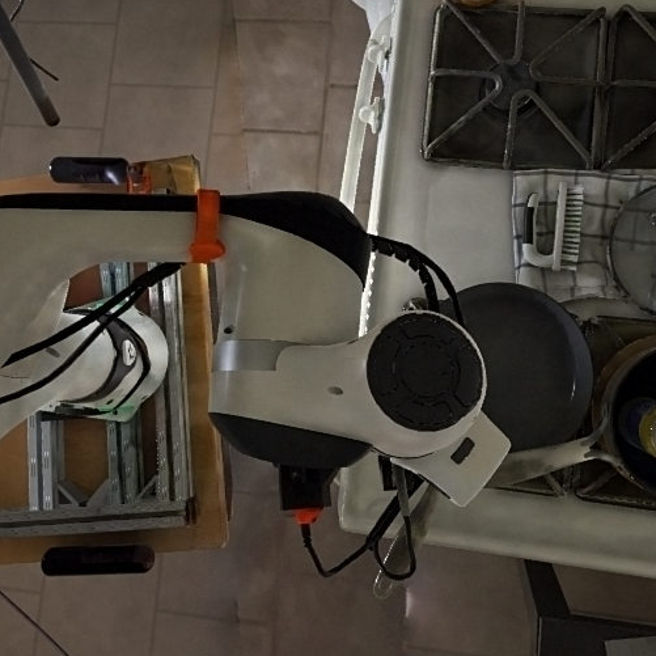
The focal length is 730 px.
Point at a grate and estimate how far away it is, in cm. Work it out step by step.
Pixel: (445, 3)
Edge pixels: (426, 78), (602, 91)
Size in pixels = √((602 - 426)² + (91 - 78)²) = 176 px
True size ≈ 22.0 cm
Depth = focal length × true size / size in pixels = 730 × 22.0 / 176 = 91.2 cm
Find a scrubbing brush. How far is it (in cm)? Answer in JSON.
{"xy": [572, 208], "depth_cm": 87.1}
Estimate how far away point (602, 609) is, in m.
1.69
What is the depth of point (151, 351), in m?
1.06
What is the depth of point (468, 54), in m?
0.97
